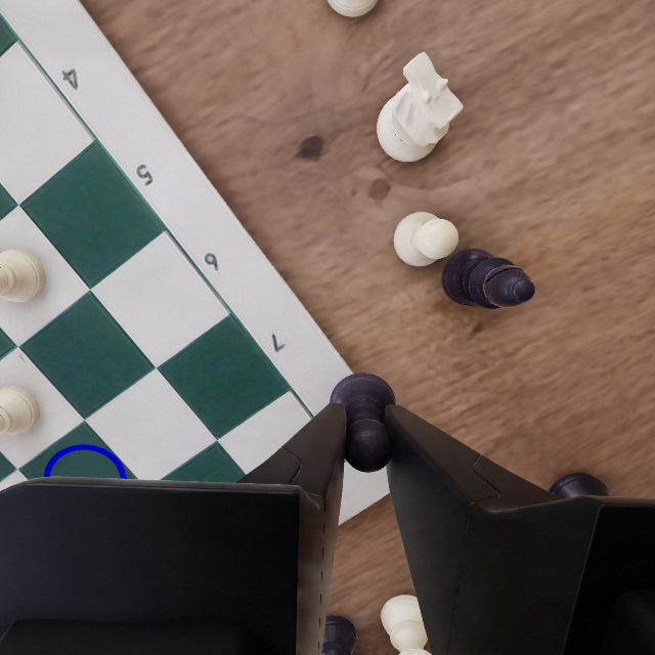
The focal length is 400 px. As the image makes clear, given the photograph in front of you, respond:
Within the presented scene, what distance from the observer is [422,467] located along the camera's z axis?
76mm

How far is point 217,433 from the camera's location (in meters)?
0.17

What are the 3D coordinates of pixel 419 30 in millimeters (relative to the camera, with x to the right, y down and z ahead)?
(31, -102, 138)

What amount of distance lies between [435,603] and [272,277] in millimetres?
114

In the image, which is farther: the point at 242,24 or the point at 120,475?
the point at 120,475

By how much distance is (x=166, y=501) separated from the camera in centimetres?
3.5

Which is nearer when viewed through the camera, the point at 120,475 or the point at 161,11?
the point at 161,11

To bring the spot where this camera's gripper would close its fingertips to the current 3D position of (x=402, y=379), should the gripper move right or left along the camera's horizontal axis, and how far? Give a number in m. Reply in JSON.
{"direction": "right", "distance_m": 0.022}

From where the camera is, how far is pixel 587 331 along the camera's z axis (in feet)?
0.52

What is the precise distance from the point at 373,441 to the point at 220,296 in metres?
0.09

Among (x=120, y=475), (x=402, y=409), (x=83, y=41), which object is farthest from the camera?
(x=120, y=475)

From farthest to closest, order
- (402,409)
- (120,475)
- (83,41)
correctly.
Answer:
(120,475) > (83,41) > (402,409)

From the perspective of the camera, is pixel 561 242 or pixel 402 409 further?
pixel 561 242

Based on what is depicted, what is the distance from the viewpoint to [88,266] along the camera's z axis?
0.502ft

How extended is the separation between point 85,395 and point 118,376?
1.7 cm

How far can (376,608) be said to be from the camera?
0.617 ft

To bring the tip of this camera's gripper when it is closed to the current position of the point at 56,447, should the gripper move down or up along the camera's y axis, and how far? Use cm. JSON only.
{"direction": "down", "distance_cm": 2.4}

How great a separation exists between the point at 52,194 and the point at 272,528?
16.2 cm

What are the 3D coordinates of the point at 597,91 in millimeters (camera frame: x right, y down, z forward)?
(95, -83, 142)

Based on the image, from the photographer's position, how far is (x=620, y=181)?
0.15 meters

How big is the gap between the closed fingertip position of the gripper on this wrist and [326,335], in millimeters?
57

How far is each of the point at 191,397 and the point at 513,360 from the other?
131 mm

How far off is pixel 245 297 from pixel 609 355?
14.7 cm

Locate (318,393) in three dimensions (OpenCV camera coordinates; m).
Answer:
(-0.004, 0.027, 0.163)

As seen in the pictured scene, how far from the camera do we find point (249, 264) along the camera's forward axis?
15.2 centimetres

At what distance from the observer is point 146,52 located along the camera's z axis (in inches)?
5.53

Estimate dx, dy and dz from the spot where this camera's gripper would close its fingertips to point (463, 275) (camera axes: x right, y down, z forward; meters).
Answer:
(0.040, -0.044, 0.034)
